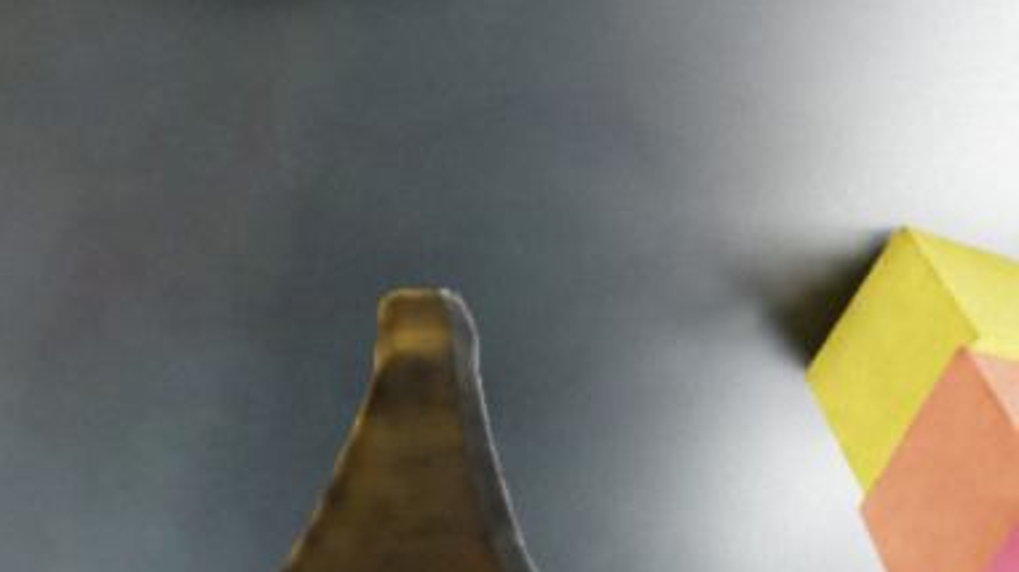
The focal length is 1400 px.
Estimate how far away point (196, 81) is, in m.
0.230
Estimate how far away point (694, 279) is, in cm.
24.7
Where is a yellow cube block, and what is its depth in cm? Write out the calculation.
Location: (972, 300)
Edge pixels: (823, 414), (1000, 256)
Size in the image = √((1000 - 823)² + (414 - 256)²) = 237 px
Actual size ≈ 4.0 cm
Distance = focal length · actual size / size in the image = 1400 · 4.0 / 237 = 23.6 cm
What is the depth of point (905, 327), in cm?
23.1
